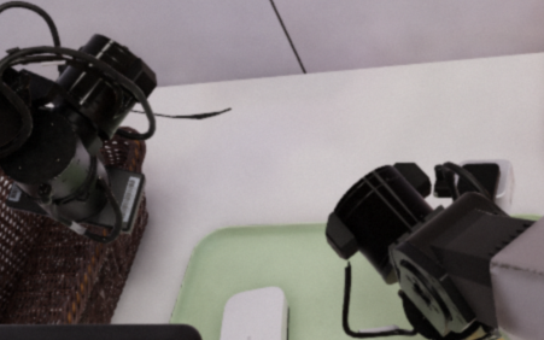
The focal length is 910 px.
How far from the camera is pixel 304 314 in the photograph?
2.854 ft

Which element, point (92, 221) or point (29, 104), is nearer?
point (29, 104)

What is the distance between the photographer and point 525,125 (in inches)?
36.38

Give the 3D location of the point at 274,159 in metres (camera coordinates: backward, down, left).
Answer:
(-1.024, -0.011, -0.003)

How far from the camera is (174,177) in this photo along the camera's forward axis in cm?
106.3

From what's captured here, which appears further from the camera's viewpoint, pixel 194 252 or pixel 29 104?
pixel 194 252

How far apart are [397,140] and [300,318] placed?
0.753ft

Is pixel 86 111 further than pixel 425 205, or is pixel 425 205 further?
pixel 86 111

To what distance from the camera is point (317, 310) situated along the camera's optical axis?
0.867 m

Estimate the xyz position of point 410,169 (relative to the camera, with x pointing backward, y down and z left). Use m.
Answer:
(-0.626, 0.000, -0.096)

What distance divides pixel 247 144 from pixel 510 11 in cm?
33.1

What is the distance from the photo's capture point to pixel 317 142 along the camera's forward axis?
101.6 cm

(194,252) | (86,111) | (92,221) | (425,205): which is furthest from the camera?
(194,252)

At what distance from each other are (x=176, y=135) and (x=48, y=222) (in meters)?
0.177

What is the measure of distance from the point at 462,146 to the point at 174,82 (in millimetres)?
406

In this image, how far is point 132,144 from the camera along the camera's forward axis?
96.8cm

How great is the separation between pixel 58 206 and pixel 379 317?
31.0 centimetres

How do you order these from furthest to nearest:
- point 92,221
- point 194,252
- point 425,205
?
point 194,252, point 92,221, point 425,205

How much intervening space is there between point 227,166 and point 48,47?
447 millimetres

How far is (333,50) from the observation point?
1.060 meters

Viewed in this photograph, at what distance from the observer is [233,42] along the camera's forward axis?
1.088 meters

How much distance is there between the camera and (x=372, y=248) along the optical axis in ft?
1.973

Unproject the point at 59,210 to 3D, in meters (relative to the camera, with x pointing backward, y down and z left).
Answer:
(-0.733, 0.031, 0.166)
